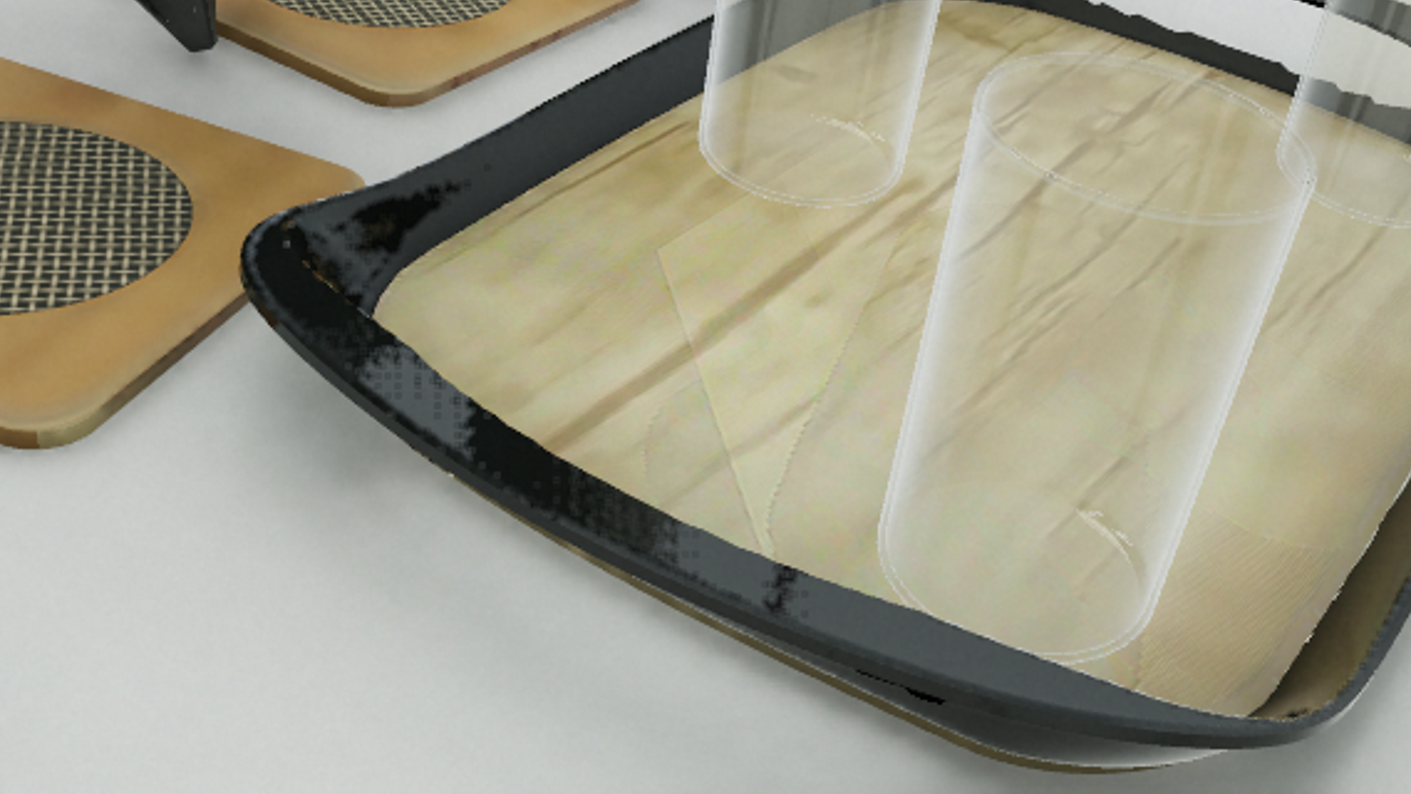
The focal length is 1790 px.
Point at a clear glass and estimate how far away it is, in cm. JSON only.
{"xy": [1146, 222], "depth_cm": 32.9}
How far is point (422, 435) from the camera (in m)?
0.364
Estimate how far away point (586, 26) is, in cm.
64.6
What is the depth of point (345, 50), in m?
0.589
